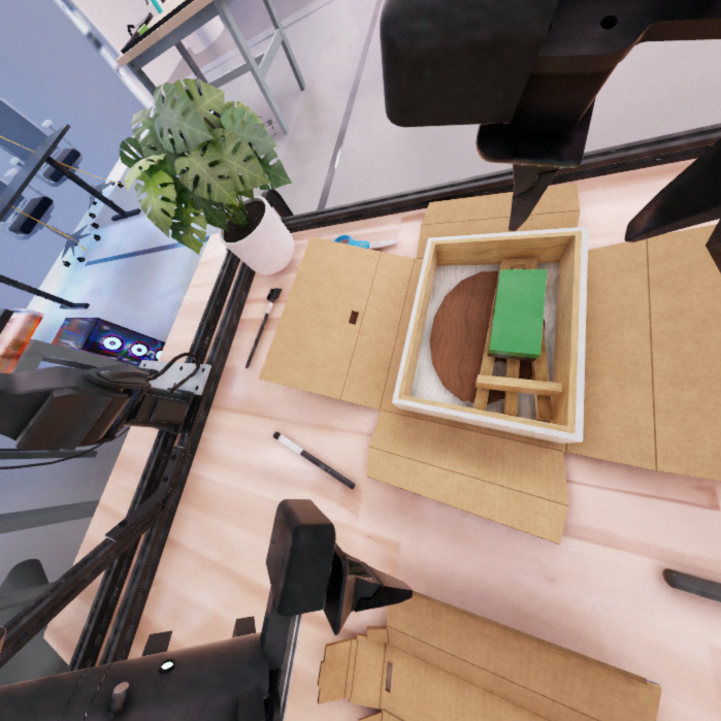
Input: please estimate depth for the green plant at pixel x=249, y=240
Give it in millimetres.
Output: 359 millimetres
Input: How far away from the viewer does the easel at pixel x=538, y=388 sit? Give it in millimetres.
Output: 208 millimetres
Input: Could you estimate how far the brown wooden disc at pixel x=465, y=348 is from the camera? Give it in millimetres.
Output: 269 millimetres
